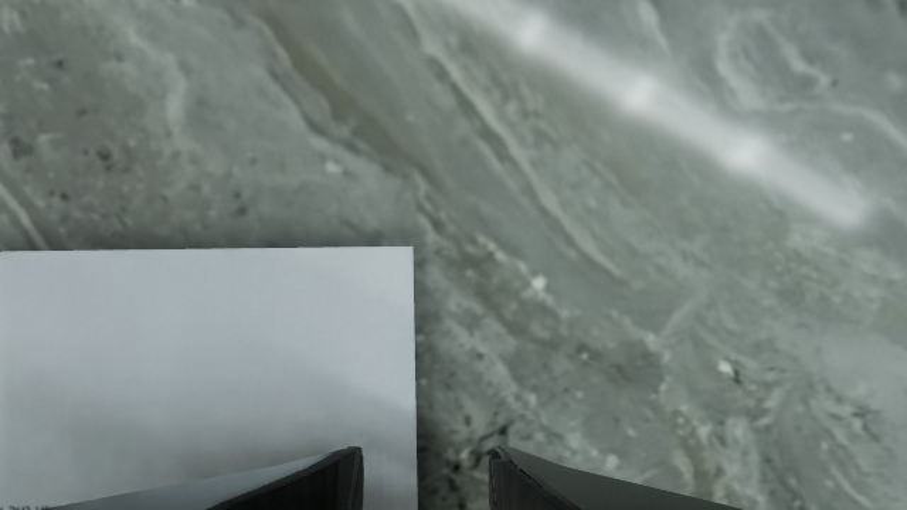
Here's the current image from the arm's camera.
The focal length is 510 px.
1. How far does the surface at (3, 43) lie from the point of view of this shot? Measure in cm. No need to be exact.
12
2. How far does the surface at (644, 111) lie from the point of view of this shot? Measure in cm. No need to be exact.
12
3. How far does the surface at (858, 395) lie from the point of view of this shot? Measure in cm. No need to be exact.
12
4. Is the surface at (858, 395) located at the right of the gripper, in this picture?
Yes.
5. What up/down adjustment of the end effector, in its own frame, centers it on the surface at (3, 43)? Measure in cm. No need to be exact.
9 up
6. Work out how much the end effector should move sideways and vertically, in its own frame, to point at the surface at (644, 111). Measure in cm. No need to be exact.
5 right / 8 up
